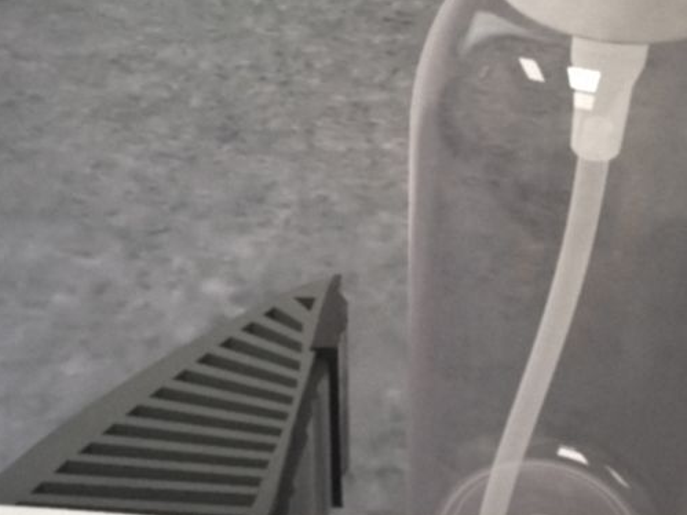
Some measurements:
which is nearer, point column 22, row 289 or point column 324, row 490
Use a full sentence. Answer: Between point column 22, row 289 and point column 324, row 490, the one closer to the camera is point column 324, row 490.
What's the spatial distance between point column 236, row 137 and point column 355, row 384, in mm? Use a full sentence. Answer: A string stretched from point column 236, row 137 to point column 355, row 384 would measure 70 mm.
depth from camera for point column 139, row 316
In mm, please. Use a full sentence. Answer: In camera coordinates, point column 139, row 316 has a depth of 209 mm.
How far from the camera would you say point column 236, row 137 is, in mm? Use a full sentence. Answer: In this image, the depth of point column 236, row 137 is roughly 244 mm.
